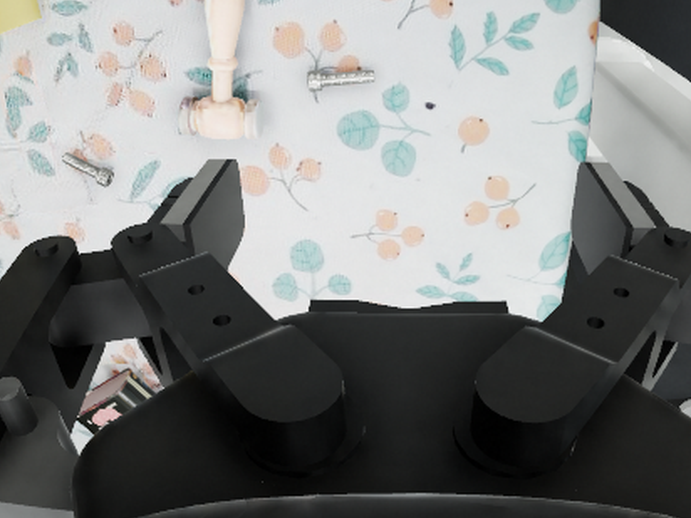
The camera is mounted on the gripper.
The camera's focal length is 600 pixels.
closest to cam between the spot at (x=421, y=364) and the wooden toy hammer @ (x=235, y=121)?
The spot at (x=421, y=364)
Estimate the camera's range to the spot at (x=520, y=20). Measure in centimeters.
About 39.9 centimeters
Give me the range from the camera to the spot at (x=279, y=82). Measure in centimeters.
About 44.5 centimeters
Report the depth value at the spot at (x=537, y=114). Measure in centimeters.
About 43.6 centimeters
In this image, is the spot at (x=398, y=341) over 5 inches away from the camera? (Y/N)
N
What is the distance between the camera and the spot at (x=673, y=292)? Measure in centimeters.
About 8.3 centimeters
